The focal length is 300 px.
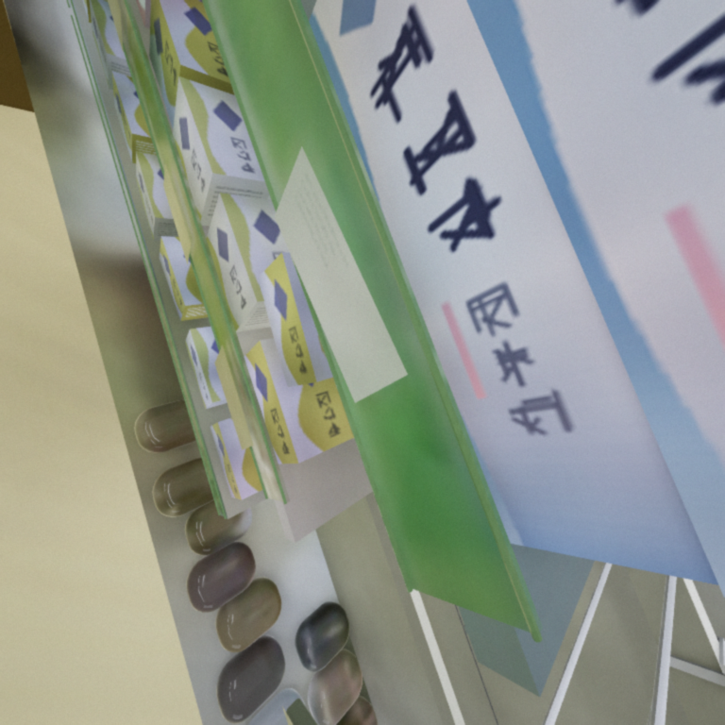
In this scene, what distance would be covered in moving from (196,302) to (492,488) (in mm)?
441

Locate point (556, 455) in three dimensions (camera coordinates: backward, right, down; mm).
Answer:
(-78, 51, 24)

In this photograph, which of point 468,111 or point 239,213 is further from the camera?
point 239,213

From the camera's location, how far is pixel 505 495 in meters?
0.091

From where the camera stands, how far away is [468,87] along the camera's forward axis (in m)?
0.074

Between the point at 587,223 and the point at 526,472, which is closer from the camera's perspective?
the point at 587,223

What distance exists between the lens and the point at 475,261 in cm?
8.3

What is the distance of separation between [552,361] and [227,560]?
2.184ft

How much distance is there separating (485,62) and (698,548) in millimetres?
117

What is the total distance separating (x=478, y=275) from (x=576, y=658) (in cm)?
20.9

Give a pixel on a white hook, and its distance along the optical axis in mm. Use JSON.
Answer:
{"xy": [658, 710], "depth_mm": 126}

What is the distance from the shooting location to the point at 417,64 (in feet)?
0.271

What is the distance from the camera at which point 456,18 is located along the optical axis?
7.3 centimetres

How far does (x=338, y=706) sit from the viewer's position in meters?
0.585

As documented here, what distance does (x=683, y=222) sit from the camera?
53 mm

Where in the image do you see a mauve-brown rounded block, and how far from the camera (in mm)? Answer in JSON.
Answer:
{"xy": [207, 596], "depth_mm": 515}

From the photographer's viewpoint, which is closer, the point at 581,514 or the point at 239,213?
the point at 581,514

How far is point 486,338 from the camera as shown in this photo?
0.085 m

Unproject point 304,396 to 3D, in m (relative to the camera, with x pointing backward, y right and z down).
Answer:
(-0.244, -0.047, 0.028)
